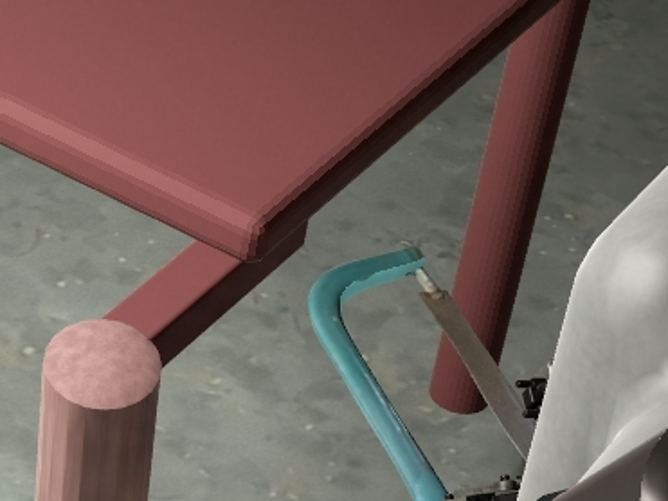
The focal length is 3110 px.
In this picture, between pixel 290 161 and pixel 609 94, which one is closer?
pixel 290 161

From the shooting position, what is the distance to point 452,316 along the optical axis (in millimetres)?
1951

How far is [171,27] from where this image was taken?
170.5 cm

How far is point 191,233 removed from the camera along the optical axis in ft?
5.223

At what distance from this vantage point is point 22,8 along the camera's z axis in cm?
169.6

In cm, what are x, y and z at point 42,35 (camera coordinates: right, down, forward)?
(-15.7, -11.6, 167.7)

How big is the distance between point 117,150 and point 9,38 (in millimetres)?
111

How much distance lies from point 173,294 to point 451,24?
11.30 inches

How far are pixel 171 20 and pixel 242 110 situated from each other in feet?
0.295

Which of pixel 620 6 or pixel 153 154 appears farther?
pixel 620 6

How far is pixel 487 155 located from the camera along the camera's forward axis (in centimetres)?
206.4

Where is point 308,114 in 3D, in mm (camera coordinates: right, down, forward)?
(-13, -72, 1657)

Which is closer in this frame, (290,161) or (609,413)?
(609,413)

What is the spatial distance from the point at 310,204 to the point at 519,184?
46.7 centimetres

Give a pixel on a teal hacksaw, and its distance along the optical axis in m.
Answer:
(523, 429), 1.888 m

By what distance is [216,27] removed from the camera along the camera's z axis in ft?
5.617

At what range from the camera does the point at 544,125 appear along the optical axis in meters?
2.033

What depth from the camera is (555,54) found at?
2.000 m
